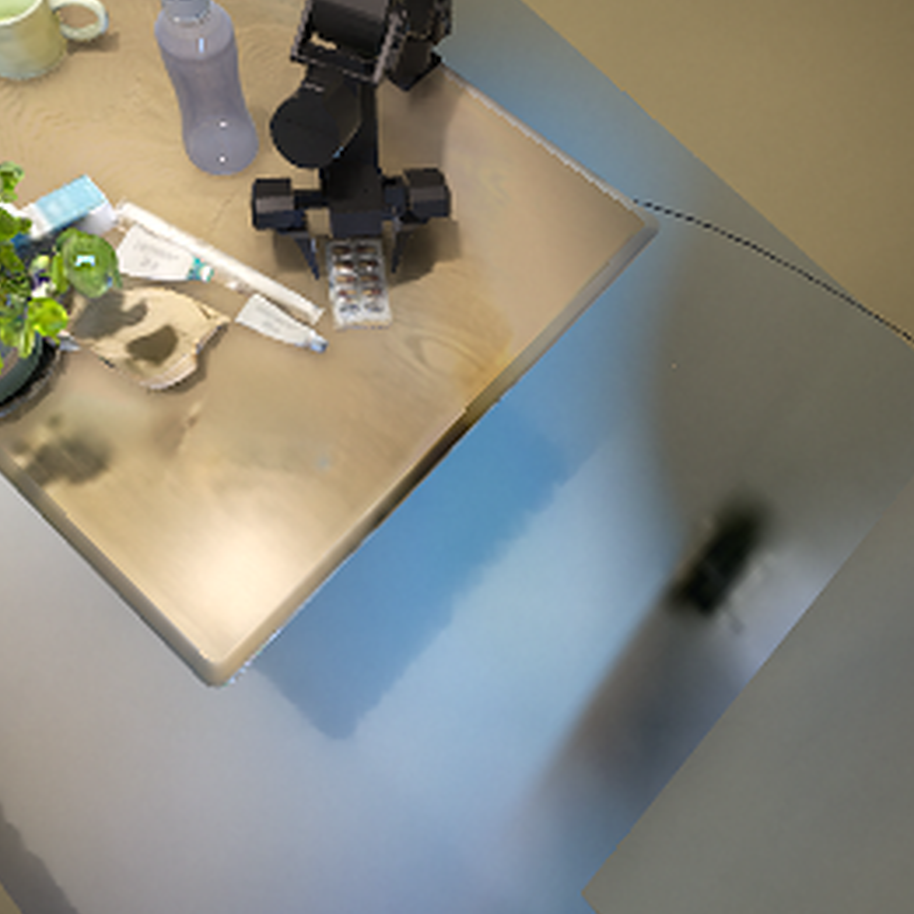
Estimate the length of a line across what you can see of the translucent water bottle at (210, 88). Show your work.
Actual size ≈ 6.4 cm
Edges: (175, 98), (241, 81)
Apparent size = √((241 − 175)² + (98 − 81)²) = 68 px
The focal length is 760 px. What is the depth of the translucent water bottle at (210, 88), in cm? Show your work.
Distance from the camera = focal length × actual size ÷ apparent size = 760 × 6.4 ÷ 68 = 71.5 cm
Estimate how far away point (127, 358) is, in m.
0.679
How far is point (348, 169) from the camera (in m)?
0.672
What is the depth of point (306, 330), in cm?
74.4
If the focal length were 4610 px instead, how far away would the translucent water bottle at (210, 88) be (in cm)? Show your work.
Distance from the camera = focal length × actual size ÷ apparent size = 4610 × 6.4 ÷ 68 = 433.9 cm
